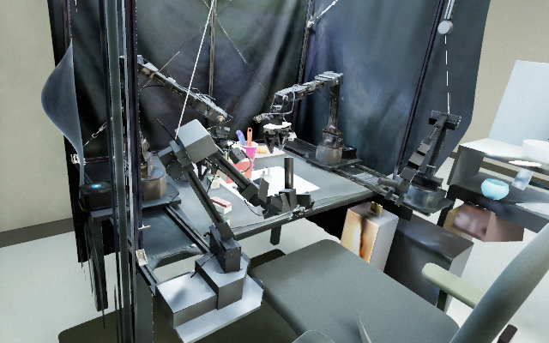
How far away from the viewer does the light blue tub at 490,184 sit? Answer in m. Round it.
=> The camera is 1.5m from the light blue tub at 490,184.
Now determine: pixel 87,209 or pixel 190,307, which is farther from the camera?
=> Pixel 87,209 is more distant.
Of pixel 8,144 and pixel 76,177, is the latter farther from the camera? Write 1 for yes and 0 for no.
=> 0
